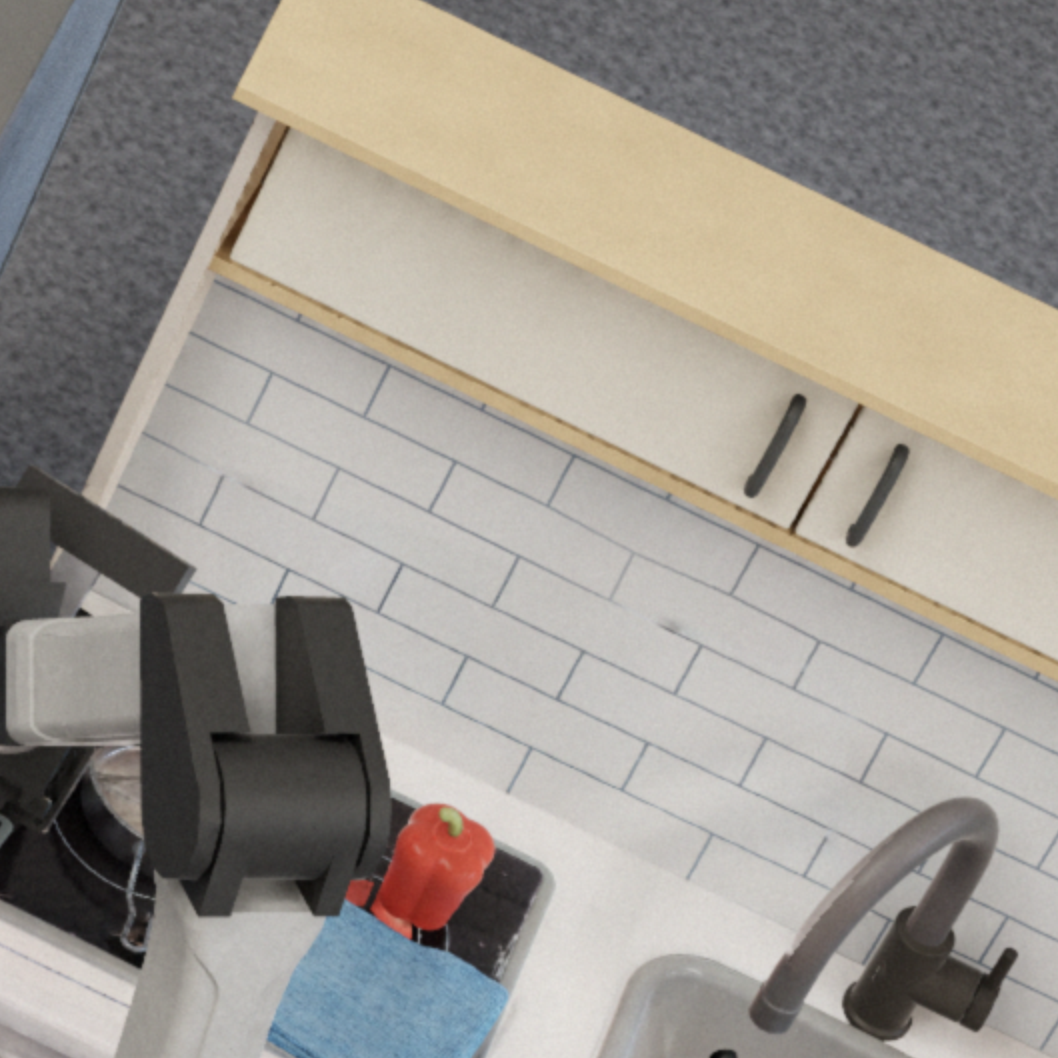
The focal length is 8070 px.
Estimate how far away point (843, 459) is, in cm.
376.1
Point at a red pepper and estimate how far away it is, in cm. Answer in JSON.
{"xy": [435, 885], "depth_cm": 391.8}
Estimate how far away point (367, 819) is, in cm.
343.0
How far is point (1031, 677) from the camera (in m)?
3.90
